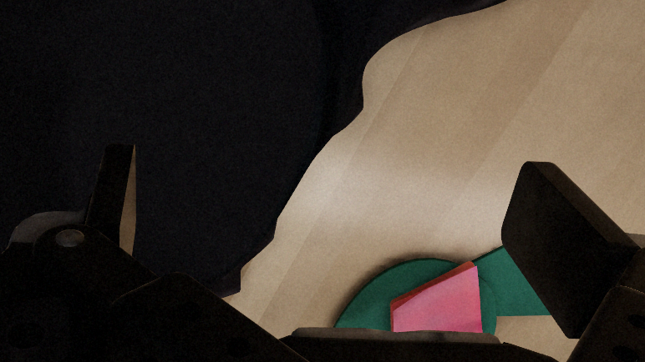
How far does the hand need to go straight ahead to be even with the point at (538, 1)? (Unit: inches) 9.6 inches
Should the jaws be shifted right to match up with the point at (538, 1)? yes
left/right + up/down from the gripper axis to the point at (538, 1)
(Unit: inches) 6.3 inches to the right, 0.8 inches down
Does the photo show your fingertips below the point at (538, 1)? yes
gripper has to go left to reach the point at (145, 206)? yes
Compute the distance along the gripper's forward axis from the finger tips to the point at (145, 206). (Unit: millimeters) 92 millimeters
